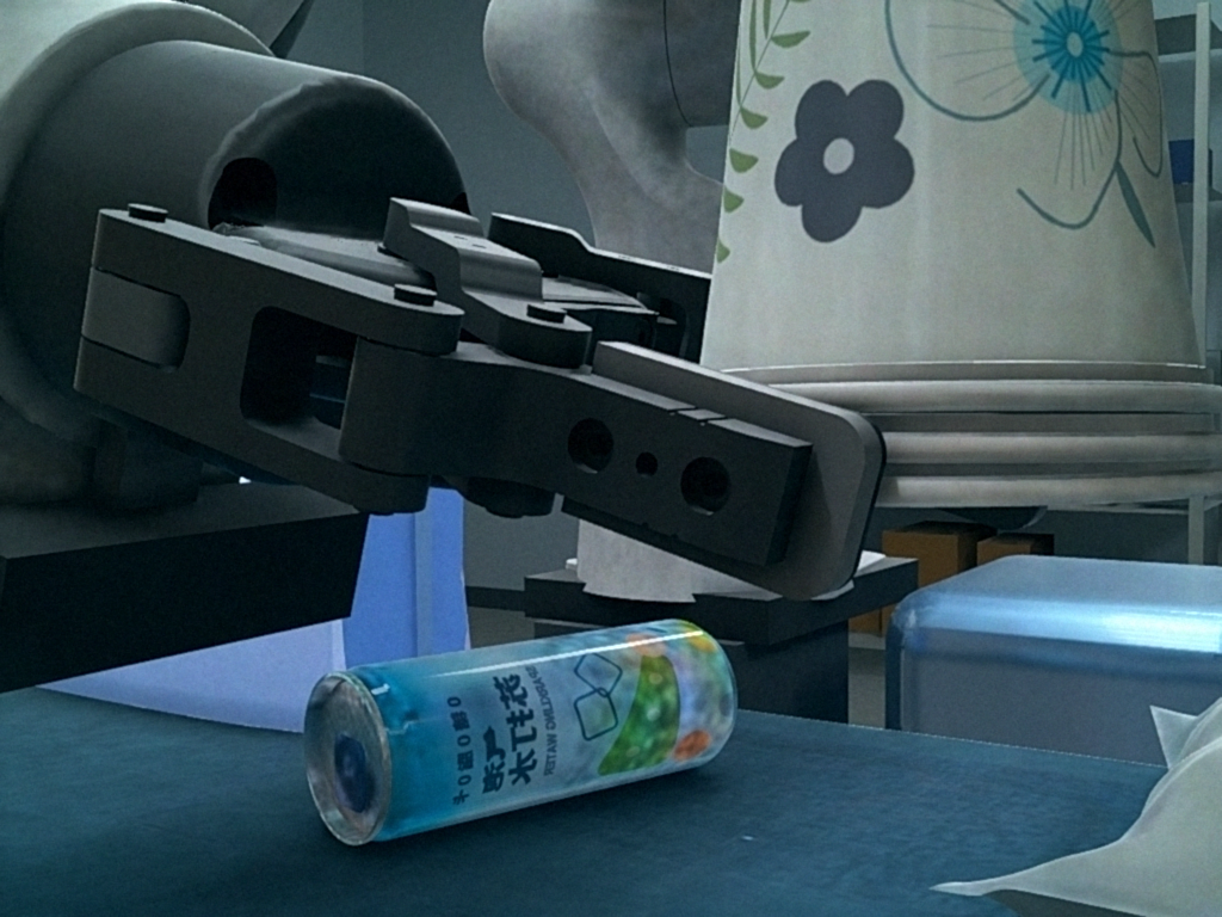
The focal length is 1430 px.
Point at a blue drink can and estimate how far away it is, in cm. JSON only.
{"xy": [568, 734], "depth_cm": 46.4}
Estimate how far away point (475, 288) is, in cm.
19.1
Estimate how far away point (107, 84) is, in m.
0.247
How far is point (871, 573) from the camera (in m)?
0.882
